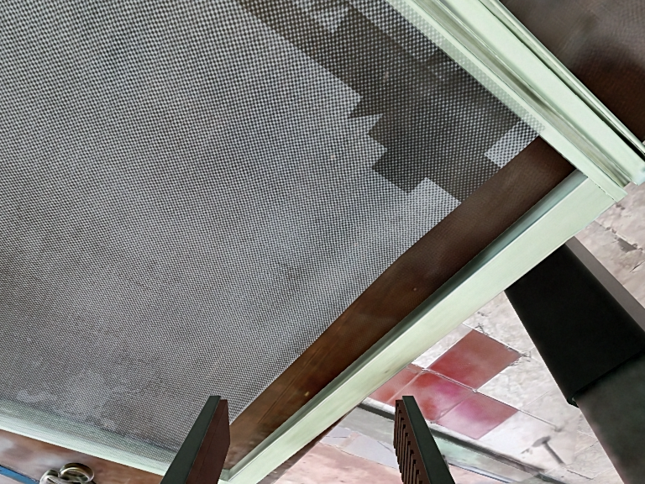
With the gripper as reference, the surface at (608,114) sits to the right.
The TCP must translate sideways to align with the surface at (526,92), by 15.7 centimetres right.
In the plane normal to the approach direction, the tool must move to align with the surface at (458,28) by 9.8 centimetres right and 19.0 centimetres up.
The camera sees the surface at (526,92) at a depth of 29.1 centimetres.
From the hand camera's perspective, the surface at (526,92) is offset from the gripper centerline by 15.1 centimetres up.
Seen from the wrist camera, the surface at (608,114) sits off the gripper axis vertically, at 13.4 centimetres up.
